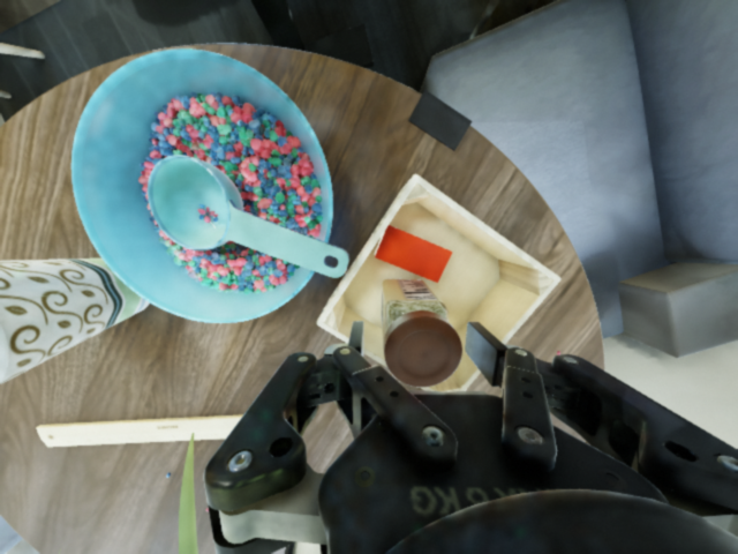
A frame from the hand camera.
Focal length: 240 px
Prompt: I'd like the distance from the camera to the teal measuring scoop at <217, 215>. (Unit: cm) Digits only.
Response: 19.0

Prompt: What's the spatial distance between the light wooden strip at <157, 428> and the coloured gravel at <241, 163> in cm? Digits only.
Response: 31.3

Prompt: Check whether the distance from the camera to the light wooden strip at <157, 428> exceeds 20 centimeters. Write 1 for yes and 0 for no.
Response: 1

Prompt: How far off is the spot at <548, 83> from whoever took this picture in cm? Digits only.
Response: 73.0

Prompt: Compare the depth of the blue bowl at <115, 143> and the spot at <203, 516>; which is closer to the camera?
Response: blue bowl at <115, 143>

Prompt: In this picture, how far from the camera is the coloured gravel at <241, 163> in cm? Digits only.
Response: 17.9

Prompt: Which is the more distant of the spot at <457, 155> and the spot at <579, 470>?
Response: spot at <457, 155>

